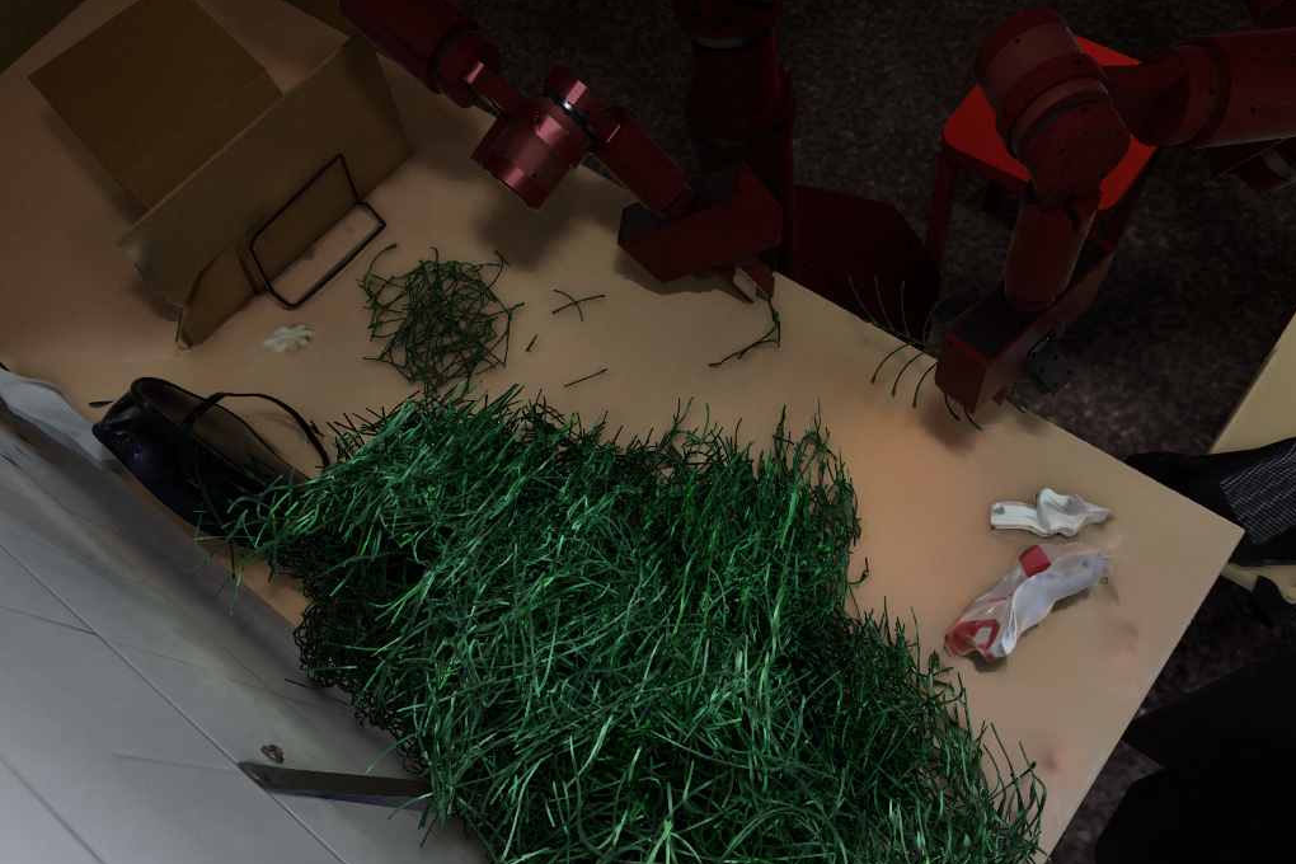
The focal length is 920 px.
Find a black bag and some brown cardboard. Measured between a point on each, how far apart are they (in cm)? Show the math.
Black bag: at (1291, 483), depth ≈ 87.1 cm
Brown cardboard: at (344, 117), depth ≈ 98.1 cm
Offset in the image plane ≈ 102.4 cm
Depth offset = 98.1 - 87.1 = 11.0 cm
Distance = sqrt(offset in the image plane^2 + depth offset^2) = sqrt(102.4^2 + 11.0^2) = 103.0 cm
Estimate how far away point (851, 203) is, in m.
1.68
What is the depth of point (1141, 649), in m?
0.81
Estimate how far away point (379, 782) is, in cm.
72.4
